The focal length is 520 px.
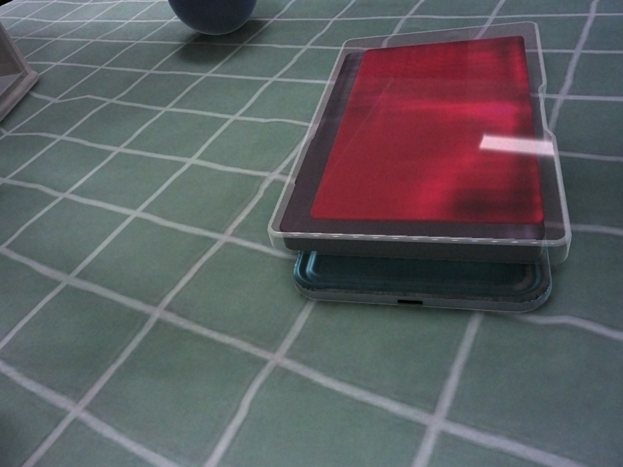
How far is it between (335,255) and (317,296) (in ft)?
0.05

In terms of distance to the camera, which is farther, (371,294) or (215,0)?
(215,0)

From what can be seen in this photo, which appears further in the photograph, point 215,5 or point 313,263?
point 215,5

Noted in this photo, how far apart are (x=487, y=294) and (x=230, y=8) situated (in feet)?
0.84

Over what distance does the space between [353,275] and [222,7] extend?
0.23 m

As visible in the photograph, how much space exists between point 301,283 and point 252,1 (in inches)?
9.45

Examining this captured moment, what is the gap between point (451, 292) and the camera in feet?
0.49

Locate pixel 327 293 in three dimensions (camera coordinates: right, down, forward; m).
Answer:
(0.005, 0.018, 0.159)

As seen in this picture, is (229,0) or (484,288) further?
(229,0)

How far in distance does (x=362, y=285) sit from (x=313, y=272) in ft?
0.05

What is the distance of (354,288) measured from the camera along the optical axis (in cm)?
15.6

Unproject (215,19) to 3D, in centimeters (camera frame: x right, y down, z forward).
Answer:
(-6.1, -13.5, 32.6)

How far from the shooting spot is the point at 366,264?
16.1cm

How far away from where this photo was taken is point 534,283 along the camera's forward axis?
0.15 meters

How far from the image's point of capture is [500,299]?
0.477 feet

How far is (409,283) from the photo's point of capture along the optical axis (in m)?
0.15

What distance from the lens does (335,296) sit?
15.9 centimetres

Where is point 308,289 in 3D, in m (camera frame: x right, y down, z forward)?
(-0.001, 0.017, 0.161)

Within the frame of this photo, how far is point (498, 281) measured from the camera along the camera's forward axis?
147 millimetres

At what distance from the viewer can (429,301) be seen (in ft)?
0.49
